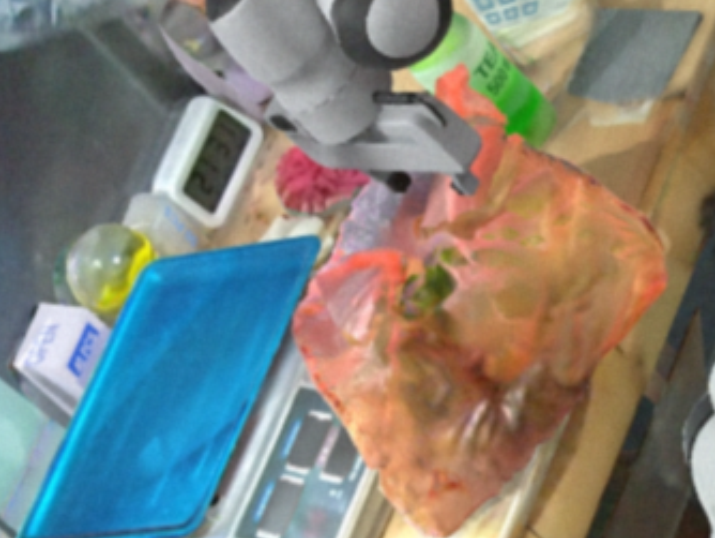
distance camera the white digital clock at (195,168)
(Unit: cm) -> About 441 cm.
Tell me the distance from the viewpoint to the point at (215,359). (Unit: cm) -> About 407 cm.
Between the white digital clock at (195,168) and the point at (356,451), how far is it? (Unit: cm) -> About 55 cm.
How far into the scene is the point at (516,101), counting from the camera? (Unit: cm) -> About 412 cm.
